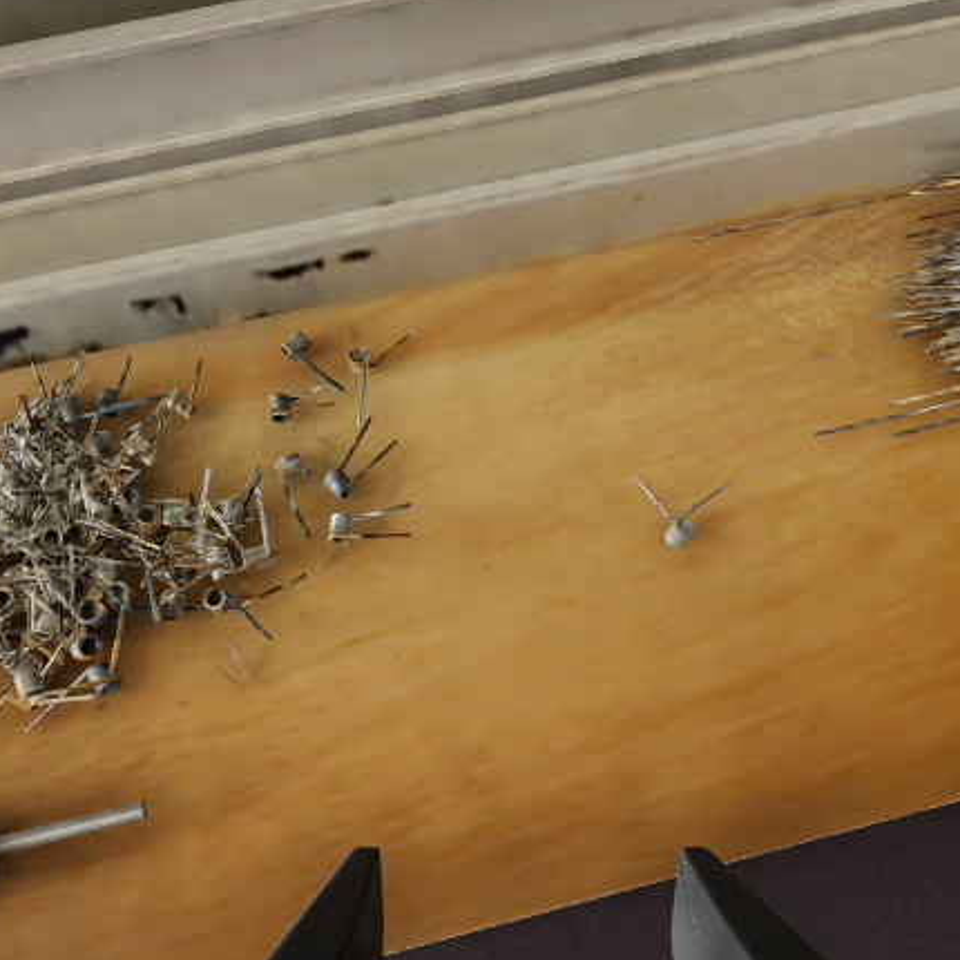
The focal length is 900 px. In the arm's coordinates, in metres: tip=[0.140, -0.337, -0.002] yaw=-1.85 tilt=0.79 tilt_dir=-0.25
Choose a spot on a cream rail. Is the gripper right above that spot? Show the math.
Cream rail: at (362, 43)
Spot straight below the gripper: (521, 891)
Gap right in the image ≈ -0.027 m
Gap up in the image ≈ 0.139 m
Image right, in the arm's axes = (cos(yaw), sin(yaw)) = (cos(-1.85), sin(-1.85)) = (-0.276, -0.961)
Image up, in the arm's axes = (-sin(yaw), cos(yaw)) = (0.961, -0.276)
Move = gap right × image right + gap up × image up = -0.027 × (-0.276, -0.961) + 0.139 × (0.961, -0.276) = (0.141, -0.012) m
Target = tip + move = (0.140, -0.337) + (0.141, -0.012) = (0.281, -0.349) m
Length of the move = √(0.141² + (-0.012)²) = 0.142 m
Lined up (within 0.02 m)? 0.142 ≥ 0.02, so no
